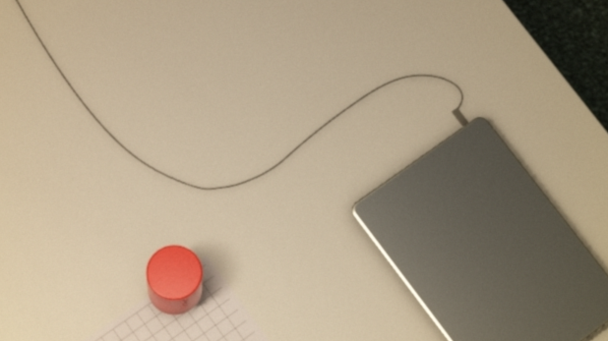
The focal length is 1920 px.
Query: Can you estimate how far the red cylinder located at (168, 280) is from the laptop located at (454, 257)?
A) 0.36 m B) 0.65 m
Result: A
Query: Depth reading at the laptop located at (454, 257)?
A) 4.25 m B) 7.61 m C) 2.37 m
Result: C
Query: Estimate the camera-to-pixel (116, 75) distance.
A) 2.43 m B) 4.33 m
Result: A
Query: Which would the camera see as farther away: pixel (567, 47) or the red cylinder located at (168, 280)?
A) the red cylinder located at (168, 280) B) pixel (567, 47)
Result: B
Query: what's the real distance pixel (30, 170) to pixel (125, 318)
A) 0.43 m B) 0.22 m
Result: B
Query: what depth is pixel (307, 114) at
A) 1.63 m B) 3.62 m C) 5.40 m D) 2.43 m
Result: D
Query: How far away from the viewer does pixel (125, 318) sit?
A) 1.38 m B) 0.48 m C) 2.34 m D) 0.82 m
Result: C
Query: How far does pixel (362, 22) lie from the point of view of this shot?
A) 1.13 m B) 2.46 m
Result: B
